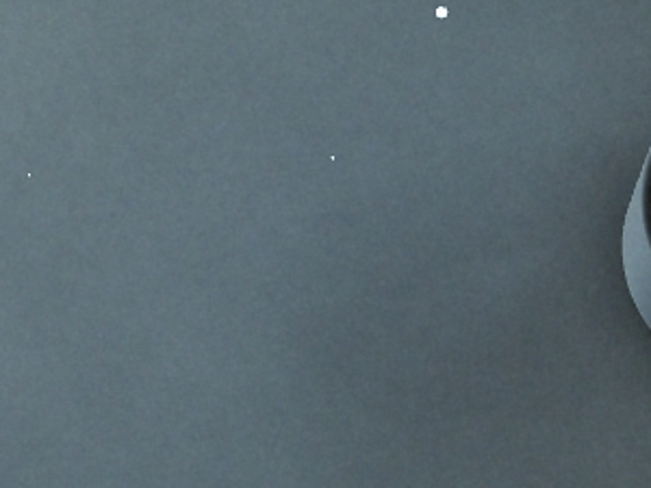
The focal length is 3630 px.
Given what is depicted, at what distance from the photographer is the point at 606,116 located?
69.6cm

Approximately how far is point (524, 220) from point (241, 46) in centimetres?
6.4

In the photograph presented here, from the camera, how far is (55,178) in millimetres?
693

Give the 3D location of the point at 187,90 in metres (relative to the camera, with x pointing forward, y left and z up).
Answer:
(0.697, 0.026, 0.030)

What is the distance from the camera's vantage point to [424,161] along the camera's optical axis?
69.4 cm

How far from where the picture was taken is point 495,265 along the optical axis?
68.8 centimetres

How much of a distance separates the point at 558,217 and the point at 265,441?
0.070m

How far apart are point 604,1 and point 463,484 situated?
0.099m

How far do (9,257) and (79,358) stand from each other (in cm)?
2.4

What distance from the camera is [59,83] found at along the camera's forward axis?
69.8 centimetres

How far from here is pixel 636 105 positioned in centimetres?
69.6

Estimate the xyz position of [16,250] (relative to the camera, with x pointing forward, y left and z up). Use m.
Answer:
(0.690, 0.059, -0.001)

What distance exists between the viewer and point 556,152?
2.276 ft

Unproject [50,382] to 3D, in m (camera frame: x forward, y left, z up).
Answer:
(0.683, 0.051, -0.026)

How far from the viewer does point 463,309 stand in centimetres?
68.6

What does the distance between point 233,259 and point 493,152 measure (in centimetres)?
5.4

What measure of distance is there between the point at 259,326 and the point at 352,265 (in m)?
0.021

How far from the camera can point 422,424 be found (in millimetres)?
681
